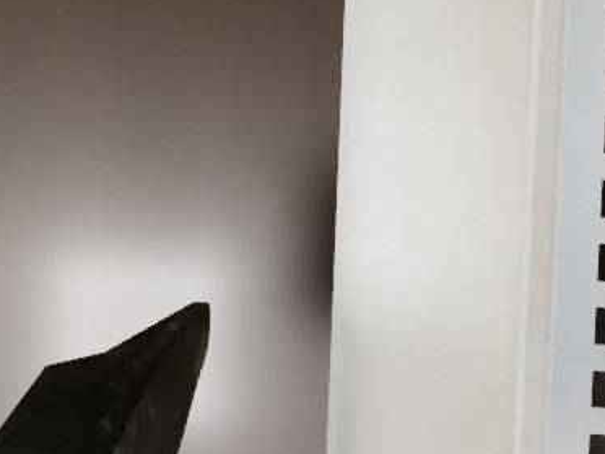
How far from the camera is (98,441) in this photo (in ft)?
0.28

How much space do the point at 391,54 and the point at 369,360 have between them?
3.6 cm

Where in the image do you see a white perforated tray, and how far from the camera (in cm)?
[461,144], 10.2 cm

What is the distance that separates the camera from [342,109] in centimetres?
11.2

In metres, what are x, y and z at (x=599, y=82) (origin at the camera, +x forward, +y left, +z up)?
(0.142, -0.049, 0.024)

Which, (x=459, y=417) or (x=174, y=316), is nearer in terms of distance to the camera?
(x=459, y=417)

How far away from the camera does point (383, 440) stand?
10.5cm

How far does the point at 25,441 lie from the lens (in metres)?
0.09

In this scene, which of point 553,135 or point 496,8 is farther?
point 553,135

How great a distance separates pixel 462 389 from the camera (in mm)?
104

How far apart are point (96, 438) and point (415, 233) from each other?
0.04 m

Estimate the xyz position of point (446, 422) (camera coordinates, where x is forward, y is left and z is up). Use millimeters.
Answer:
(104, -17, -23)

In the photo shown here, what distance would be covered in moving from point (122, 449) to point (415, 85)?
0.05 m

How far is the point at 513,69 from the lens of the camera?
0.10 meters

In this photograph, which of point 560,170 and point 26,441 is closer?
point 26,441

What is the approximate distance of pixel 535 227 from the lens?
114 millimetres

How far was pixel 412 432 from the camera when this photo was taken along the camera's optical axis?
104 mm

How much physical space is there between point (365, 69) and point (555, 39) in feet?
0.12
